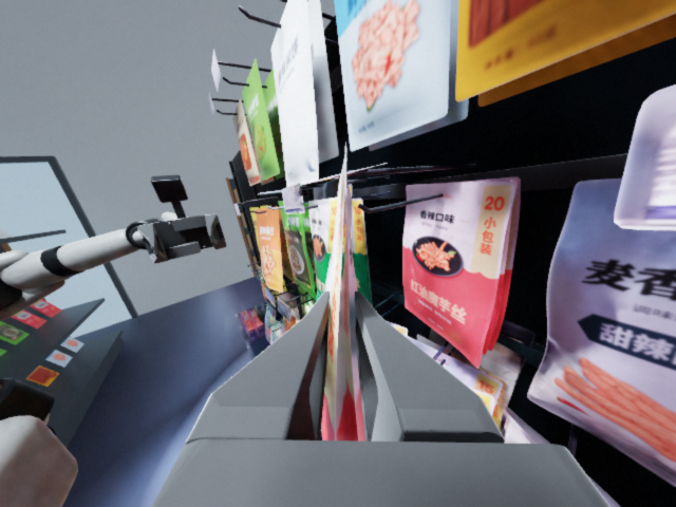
Is the white bag at (295, 151) less than 70cm out from the lens?
A) No
B) Yes

B

Next: the light blue bag at (390, 35) or the surface at (585, 34), which is closer to the camera?
A) the surface at (585, 34)
B) the light blue bag at (390, 35)

A

What's the distance from my viewpoint to the orange snack bag at (271, 219)?
A) 60.7cm
B) 30.6cm

A

How far into the scene is the surface at (363, 289), counting from the camera?
A) 45.7cm
B) 99.4cm
C) 216.2cm

A

